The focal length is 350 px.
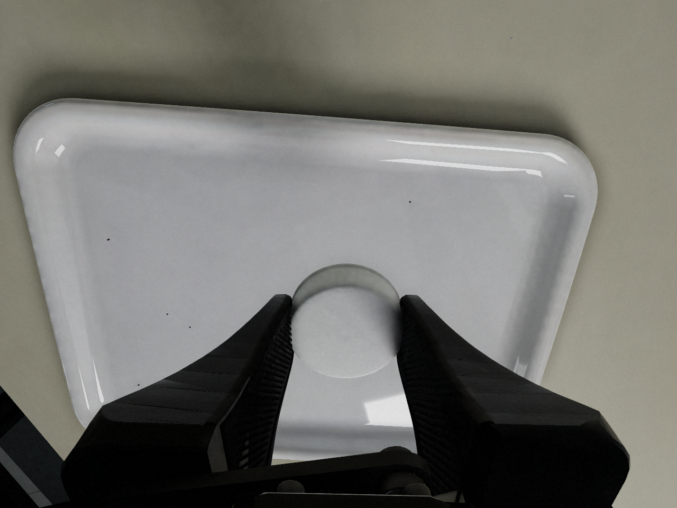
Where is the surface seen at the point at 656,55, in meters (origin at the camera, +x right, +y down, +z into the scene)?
(0.136, -0.085, 0.151)

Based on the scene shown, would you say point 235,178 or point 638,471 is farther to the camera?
point 638,471

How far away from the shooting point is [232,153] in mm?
162

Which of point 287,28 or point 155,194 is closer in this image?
point 287,28

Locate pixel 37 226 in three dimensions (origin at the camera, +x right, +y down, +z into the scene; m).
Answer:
(-0.140, -0.013, 0.163)

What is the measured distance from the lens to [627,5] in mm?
145

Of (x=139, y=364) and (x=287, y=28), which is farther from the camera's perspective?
(x=139, y=364)

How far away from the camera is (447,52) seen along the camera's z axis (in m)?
0.150

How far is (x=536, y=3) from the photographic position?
144 mm

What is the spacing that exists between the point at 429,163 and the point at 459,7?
63 mm

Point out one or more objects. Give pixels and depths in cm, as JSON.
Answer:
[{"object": "white bottle cap", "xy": [354, 297], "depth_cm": 11.1}]

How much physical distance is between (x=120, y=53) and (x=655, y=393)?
13.35 inches

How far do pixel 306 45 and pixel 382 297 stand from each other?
112 millimetres

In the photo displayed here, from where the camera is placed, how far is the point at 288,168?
6.46 inches

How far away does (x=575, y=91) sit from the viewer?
0.156 metres

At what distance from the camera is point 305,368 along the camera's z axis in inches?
7.96

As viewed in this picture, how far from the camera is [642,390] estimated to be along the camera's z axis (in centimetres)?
21.3

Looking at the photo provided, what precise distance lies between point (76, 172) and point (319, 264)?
12.2 centimetres
